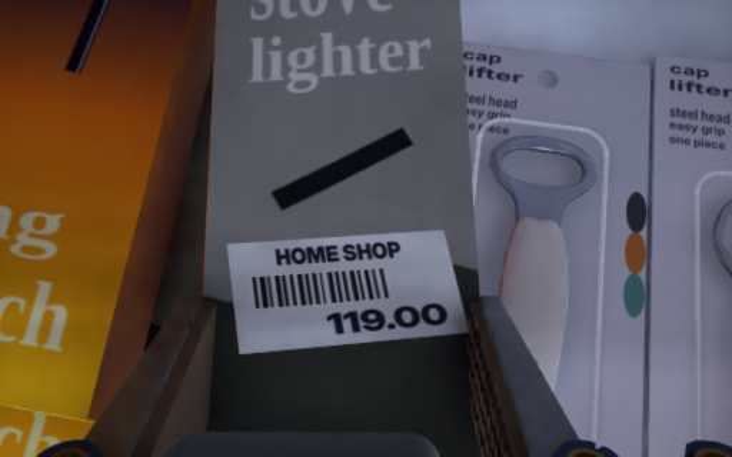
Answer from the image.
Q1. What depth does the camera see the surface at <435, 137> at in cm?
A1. Depth: 17.6 centimeters.

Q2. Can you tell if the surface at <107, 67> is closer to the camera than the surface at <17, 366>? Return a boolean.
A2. False

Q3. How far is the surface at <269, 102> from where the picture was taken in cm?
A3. 17.9 centimeters, roughly.

